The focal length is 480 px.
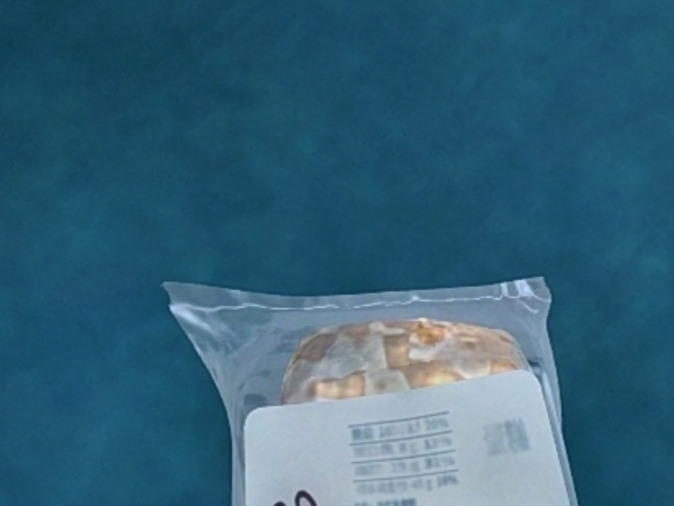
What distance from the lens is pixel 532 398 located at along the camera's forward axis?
0.090 metres

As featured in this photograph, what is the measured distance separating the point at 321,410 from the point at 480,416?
0.032m

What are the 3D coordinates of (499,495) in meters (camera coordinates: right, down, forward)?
(0.032, 0.048, 0.084)

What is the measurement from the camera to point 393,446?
0.299 ft

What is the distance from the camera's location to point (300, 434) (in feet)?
0.320

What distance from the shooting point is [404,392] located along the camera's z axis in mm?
93

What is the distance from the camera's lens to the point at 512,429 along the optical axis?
0.088 m

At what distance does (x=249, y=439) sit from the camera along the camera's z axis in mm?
100

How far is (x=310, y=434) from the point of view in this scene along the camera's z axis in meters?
0.097

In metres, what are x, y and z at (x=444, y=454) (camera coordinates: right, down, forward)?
(0.021, 0.041, 0.089)

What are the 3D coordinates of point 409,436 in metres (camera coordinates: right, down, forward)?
(0.015, 0.038, 0.091)

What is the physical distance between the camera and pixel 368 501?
90mm

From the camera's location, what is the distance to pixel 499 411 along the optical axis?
0.294 feet
